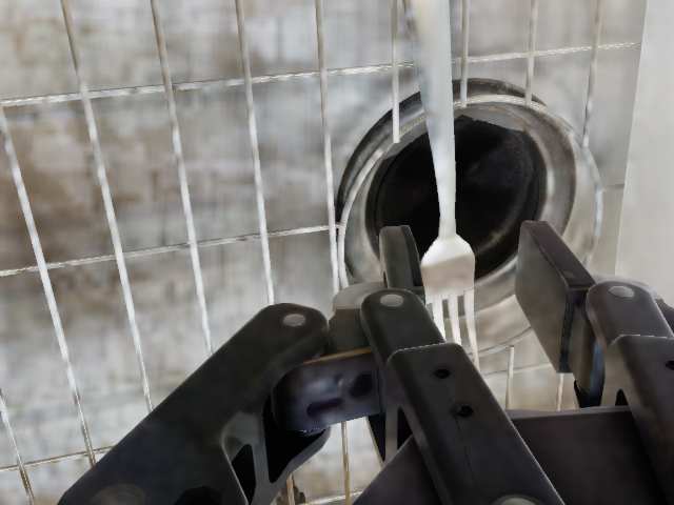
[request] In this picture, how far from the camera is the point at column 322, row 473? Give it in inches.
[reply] 13.8in
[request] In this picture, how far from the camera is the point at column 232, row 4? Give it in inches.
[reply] 9.7in
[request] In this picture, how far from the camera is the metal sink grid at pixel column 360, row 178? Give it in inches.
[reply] 10.0in
